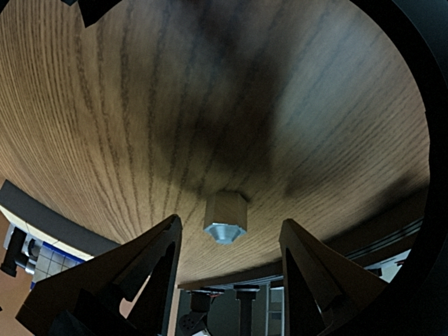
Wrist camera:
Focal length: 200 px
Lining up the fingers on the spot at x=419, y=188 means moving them 146 millimetres right and 12 millimetres up.
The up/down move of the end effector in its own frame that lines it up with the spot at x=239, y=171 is 26 millimetres up.
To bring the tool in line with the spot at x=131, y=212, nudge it left.
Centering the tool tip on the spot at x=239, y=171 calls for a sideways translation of 3 millimetres right.
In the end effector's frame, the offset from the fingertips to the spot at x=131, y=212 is 83 millimetres left, 28 millimetres down and 36 millimetres forward.
